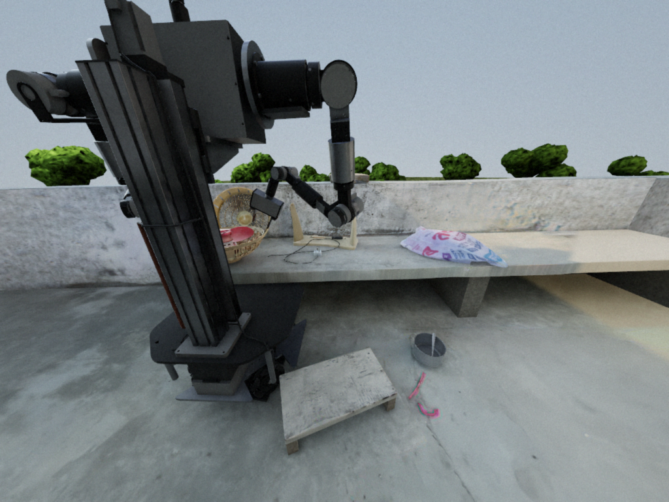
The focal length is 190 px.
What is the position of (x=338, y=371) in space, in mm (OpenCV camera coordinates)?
(15, 489, 788)

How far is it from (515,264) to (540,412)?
627 mm

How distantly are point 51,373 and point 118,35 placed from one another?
141.5 cm

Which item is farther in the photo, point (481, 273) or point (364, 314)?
point (364, 314)

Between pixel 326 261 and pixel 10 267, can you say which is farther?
pixel 10 267

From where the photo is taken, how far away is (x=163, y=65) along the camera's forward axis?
454 mm

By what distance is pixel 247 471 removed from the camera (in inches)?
23.57

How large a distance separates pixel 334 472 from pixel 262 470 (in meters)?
0.223

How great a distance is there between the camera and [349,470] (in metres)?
0.597

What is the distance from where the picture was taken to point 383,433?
68.2cm

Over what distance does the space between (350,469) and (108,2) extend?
127.3 cm

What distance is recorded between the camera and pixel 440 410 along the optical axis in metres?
0.745

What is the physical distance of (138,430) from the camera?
698 millimetres

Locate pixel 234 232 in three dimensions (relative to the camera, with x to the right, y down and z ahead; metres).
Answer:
(-0.548, -0.102, 1.060)

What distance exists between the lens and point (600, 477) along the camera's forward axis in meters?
0.578

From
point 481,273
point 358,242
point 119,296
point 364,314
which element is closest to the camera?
point 481,273

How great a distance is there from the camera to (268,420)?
719 mm
